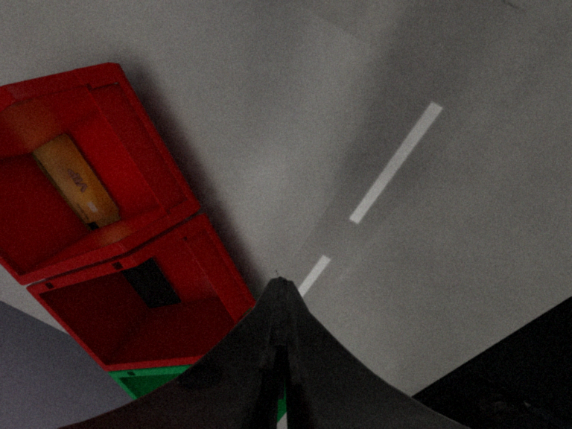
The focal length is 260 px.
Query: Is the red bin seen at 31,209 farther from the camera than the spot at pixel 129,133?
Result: Yep.
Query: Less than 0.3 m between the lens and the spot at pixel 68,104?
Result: Yep.
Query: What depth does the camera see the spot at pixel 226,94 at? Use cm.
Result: 20.1 cm.
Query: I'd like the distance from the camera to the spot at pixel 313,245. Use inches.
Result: 9.7 in.
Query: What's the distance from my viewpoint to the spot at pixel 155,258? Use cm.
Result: 29.5 cm.
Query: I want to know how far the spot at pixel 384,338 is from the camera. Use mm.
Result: 282 mm.
